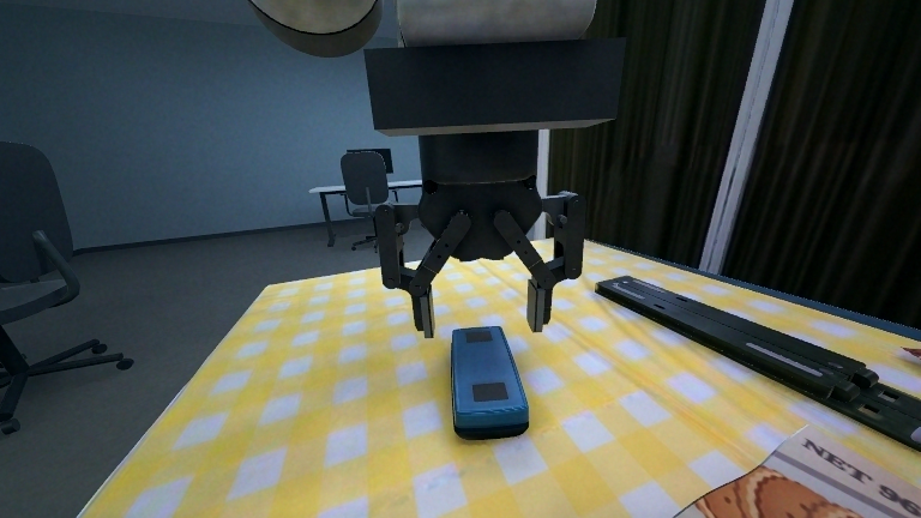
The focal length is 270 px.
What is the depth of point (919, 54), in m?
0.446
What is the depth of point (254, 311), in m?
0.406
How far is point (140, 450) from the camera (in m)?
0.204
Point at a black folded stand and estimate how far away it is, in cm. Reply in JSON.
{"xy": [777, 361], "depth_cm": 23.0}
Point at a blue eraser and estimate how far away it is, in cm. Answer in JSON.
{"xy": [475, 367], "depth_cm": 23.4}
